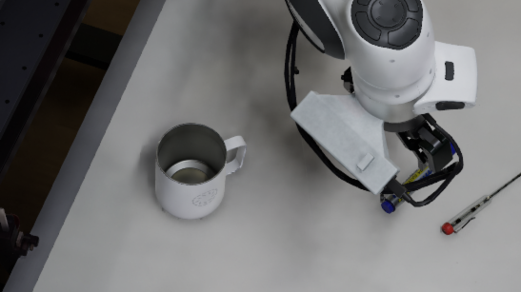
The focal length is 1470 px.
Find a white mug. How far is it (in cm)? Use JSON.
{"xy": [203, 149], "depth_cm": 179.9}
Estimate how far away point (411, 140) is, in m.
1.650
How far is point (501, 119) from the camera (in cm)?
192.2
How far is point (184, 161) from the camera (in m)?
1.820
